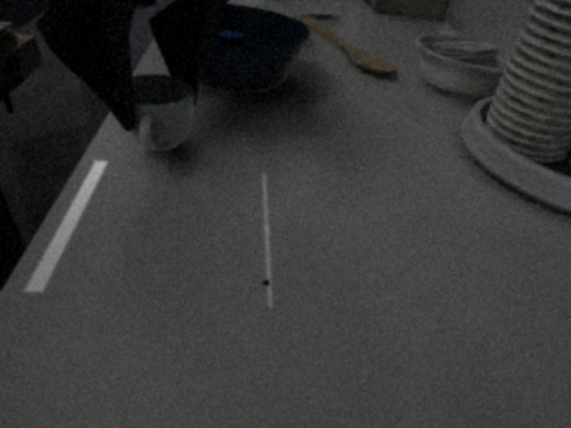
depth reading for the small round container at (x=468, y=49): 23 inches.
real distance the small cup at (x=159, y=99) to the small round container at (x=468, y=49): 18 inches.
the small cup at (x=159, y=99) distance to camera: 14 inches.
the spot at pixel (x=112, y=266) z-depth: 10 inches.
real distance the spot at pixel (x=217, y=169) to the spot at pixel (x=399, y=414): 9 inches.
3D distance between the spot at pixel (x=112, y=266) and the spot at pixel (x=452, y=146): 13 inches.
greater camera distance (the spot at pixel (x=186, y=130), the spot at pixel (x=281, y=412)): The spot at pixel (x=186, y=130).
